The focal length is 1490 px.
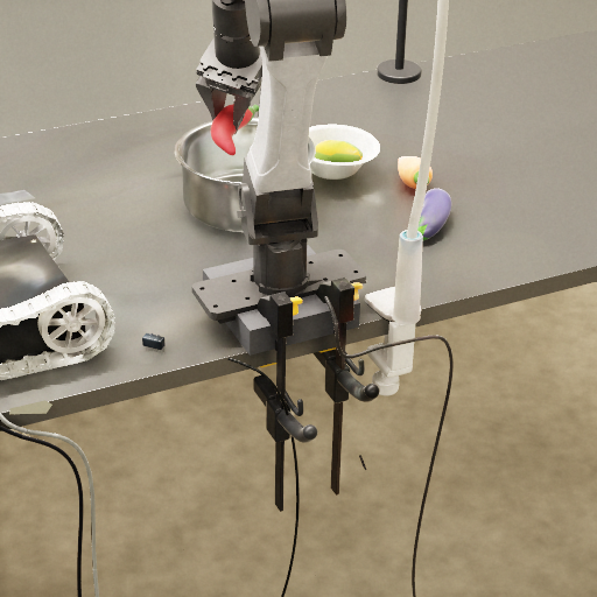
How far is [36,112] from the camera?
7.199ft

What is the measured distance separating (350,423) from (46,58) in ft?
2.953

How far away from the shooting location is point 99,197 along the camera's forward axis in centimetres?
198.9

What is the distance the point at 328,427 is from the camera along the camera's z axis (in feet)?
9.108

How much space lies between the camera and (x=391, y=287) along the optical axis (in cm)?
182.0

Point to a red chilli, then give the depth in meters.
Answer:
(224,126), 1.888 meters

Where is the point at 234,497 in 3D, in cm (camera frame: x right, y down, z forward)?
(-11.1, 34.8, 260.8)

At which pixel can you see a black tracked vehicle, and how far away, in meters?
[25,281], 1.696 meters

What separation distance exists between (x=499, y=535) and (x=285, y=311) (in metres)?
1.031

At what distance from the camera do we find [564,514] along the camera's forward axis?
258.7 cm

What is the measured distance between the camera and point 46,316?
5.356 ft

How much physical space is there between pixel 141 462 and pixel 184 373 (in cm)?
103.6

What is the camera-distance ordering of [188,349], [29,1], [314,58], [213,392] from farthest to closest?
[213,392] → [29,1] → [188,349] → [314,58]

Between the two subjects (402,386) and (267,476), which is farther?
(402,386)

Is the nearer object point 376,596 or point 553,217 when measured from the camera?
point 553,217

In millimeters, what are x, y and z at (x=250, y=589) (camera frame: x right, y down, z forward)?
(-79, 473, 2422)

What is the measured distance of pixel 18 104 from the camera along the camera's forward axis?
87.22 inches

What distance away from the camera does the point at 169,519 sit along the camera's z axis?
2558 mm

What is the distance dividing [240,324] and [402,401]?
3.902 feet
